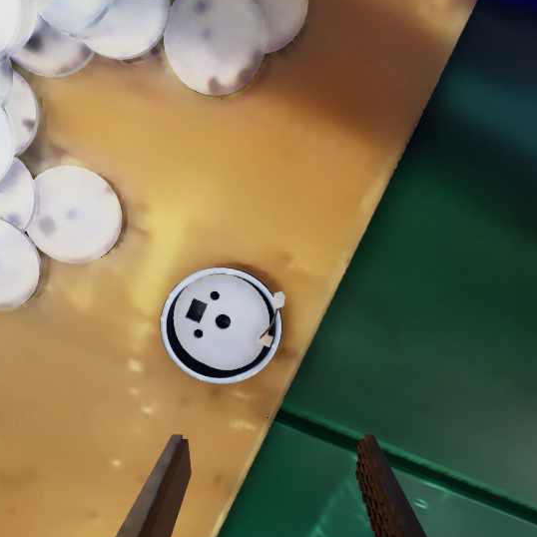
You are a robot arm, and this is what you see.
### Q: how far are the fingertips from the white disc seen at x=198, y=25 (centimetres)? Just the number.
21.0

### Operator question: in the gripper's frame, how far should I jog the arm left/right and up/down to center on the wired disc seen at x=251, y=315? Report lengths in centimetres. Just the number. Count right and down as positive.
(-1.3, -4.9)

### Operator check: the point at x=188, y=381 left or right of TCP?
left

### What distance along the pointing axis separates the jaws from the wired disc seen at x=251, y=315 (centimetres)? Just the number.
2.5

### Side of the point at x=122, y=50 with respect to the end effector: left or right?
left

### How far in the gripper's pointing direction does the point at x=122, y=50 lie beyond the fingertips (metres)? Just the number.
0.044

